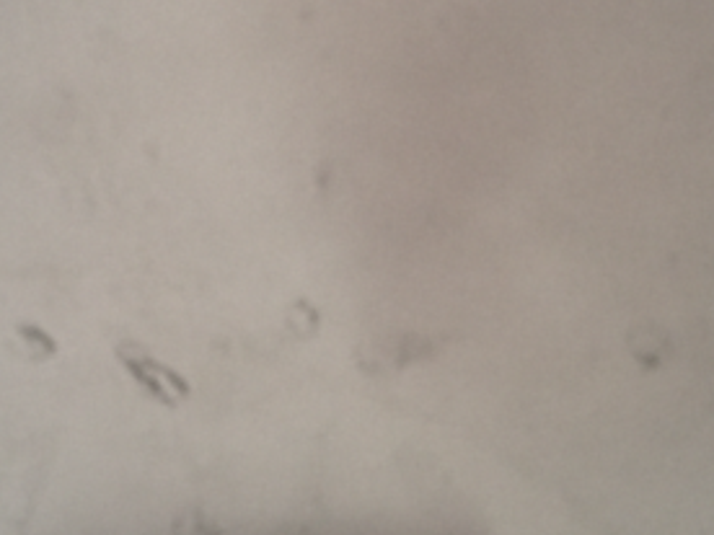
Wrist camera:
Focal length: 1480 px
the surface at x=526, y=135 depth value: 13.5 cm
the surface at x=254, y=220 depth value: 13.7 cm
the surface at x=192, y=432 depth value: 14.4 cm
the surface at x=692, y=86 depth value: 13.4 cm
